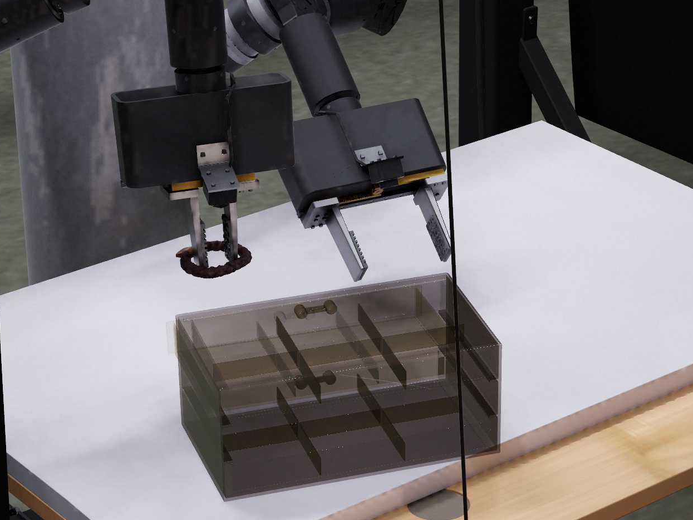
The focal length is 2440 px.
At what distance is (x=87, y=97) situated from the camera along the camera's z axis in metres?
2.42

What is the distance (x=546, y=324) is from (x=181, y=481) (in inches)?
16.11

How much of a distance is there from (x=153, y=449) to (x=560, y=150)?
71.7 centimetres

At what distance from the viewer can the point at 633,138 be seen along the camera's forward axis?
376.4 centimetres

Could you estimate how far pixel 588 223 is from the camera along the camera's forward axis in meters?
2.39

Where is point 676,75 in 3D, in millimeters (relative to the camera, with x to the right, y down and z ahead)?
(490, -273, 3628)

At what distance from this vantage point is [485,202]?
2437 millimetres

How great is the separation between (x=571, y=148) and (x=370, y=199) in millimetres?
414

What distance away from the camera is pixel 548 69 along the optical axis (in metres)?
3.62

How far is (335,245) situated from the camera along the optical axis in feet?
7.72

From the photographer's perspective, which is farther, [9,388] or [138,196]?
[138,196]

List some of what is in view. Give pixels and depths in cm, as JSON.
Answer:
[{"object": "dark brown braided hair tie", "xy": [230, 266], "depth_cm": 203.9}]

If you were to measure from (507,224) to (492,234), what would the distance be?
0.03 m

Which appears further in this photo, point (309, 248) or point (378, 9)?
point (378, 9)

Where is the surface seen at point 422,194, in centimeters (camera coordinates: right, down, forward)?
(6.9, -6.0, 221.0)

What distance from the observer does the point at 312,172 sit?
2169 mm

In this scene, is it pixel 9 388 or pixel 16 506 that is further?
pixel 16 506

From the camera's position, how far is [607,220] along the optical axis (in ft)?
7.86
